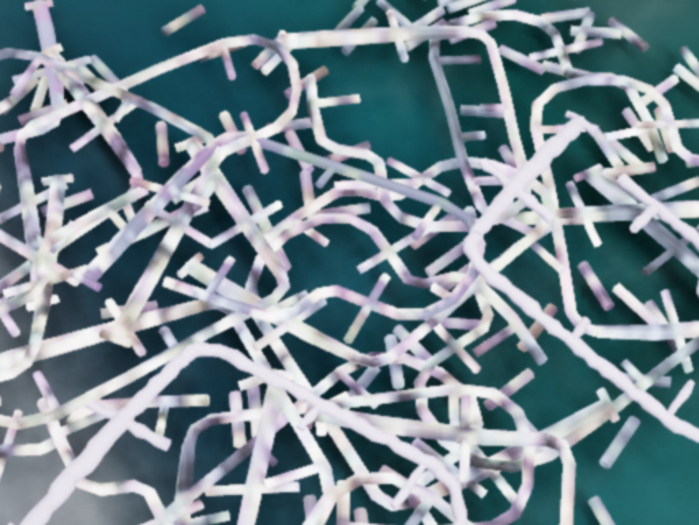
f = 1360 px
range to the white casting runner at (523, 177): 211 mm
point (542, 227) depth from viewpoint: 215 mm
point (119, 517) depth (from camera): 206 mm
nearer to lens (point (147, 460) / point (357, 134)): point (147, 460)
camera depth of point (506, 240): 230 mm
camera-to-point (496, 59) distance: 240 mm
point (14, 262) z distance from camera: 234 mm
